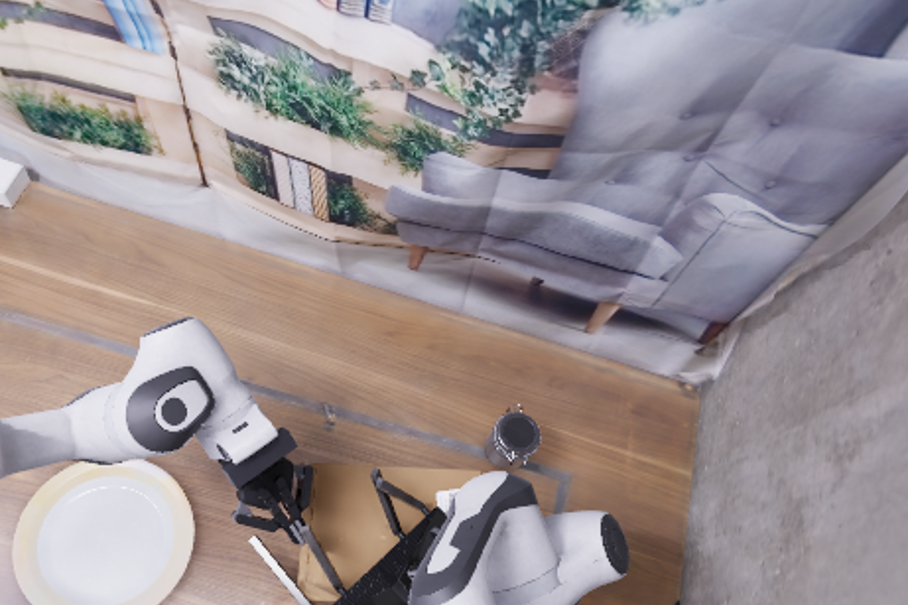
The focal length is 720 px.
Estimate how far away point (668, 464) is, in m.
1.29
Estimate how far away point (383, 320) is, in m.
1.33
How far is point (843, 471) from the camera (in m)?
0.90
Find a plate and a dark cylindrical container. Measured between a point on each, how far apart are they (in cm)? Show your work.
Plate: at (65, 570), depth ~ 108.6 cm
Dark cylindrical container: at (505, 444), depth ~ 116.7 cm
Difference in the image plane ~ 69.9 cm
Depth difference = 116.7 - 108.6 = 8.1 cm
Distance = sqrt(difference in the image plane**2 + depth difference**2) = sqrt(69.9**2 + 8.1**2) = 70.4 cm
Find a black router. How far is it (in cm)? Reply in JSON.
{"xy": [383, 600], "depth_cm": 104.2}
